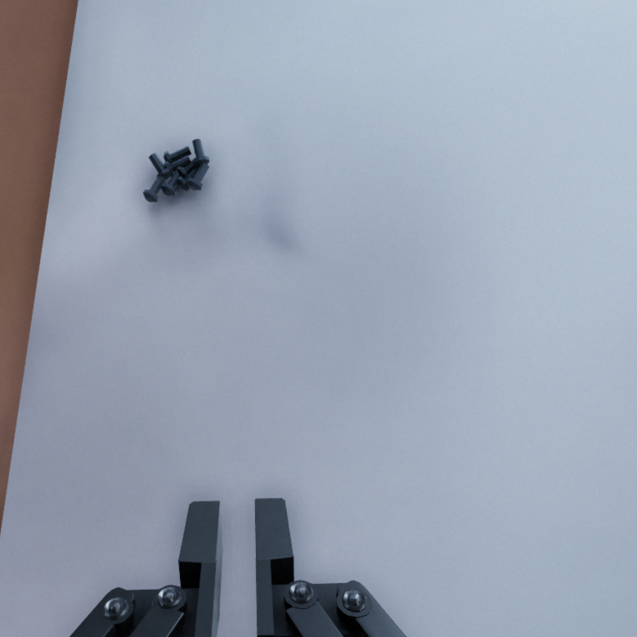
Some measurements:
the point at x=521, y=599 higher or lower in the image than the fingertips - lower
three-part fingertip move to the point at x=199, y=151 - 0.5 in left, 3.2 in up and 3.2 in forward
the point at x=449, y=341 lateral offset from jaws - 2.5 in right
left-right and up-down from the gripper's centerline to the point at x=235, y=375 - 0.0 in left and 0.8 in up
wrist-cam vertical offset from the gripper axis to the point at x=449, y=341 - 1.1 in up
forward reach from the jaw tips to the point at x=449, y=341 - 1.8 in
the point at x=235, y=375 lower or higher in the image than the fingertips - higher
